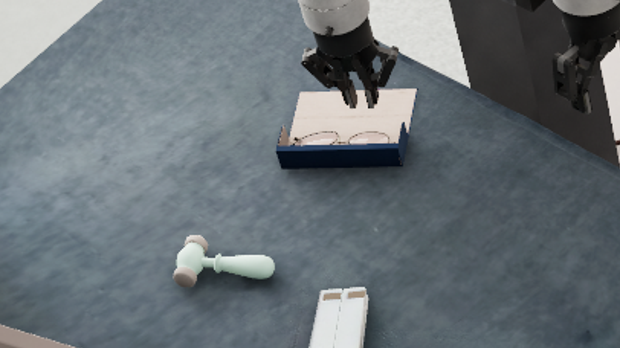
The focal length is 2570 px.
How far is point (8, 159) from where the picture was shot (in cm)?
363.5

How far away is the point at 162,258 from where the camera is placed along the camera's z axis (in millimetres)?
3440

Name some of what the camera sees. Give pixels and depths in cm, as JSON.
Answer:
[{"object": "light green toy hammer", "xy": [188, 275], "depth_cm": 336.8}, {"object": "eyeglasses", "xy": [332, 136], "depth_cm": 349.5}, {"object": "long white flat bar", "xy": [332, 344], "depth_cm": 324.8}]

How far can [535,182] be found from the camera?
3.39 meters

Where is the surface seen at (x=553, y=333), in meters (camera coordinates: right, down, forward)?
(0.304, 0.199, 3.209)

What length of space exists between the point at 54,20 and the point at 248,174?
155.2cm

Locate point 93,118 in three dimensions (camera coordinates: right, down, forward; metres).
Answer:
(-0.307, -0.079, 3.653)

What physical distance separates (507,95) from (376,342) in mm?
674

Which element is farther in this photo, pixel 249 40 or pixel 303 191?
pixel 249 40

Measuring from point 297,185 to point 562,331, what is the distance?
1.529 feet

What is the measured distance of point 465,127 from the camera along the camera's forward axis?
3.48m

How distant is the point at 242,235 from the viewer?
11.276 feet

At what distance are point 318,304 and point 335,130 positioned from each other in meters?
0.33

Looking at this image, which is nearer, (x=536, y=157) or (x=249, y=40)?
(x=536, y=157)

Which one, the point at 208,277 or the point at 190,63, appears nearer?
the point at 208,277

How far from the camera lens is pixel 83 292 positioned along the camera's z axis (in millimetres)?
3431

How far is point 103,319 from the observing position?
339.0cm

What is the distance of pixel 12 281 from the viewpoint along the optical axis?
3.47 m
